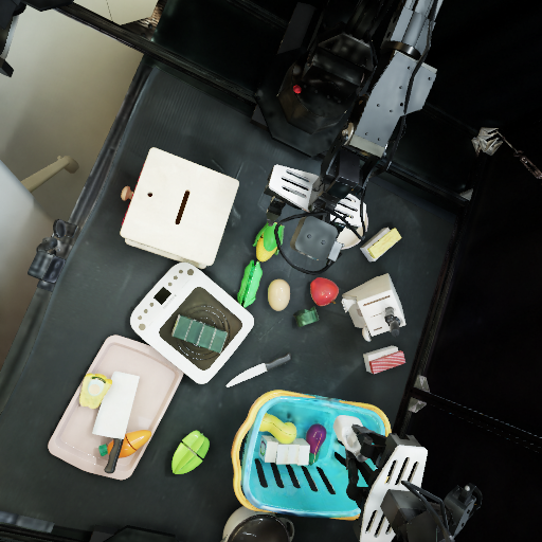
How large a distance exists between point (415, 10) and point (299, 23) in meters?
0.430

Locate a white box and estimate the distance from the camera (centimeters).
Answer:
[195, 198], 66.1 centimeters

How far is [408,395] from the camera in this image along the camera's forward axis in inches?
33.94

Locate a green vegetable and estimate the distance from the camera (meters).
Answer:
(250, 272), 0.773 meters

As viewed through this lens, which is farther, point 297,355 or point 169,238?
point 297,355

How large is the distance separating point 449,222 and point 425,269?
0.123 meters

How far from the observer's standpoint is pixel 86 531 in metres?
0.704

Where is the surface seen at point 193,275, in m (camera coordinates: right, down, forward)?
(-0.139, 0.009, 0.732)

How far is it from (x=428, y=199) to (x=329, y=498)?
2.096 feet

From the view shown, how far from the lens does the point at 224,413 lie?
2.539 feet

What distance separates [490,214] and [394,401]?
445mm

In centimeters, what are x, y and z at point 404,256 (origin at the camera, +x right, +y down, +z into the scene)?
(29.0, -3.1, 89.0)

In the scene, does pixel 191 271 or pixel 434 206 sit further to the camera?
pixel 434 206

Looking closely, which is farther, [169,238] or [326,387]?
[326,387]

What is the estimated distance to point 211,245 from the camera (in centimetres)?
66.6

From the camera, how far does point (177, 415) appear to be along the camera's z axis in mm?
750

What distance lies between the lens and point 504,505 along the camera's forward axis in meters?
0.612

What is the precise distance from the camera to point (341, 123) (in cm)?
81.9

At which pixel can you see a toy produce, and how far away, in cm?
(269, 422), 75.9 cm

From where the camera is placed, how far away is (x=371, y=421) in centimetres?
73.4
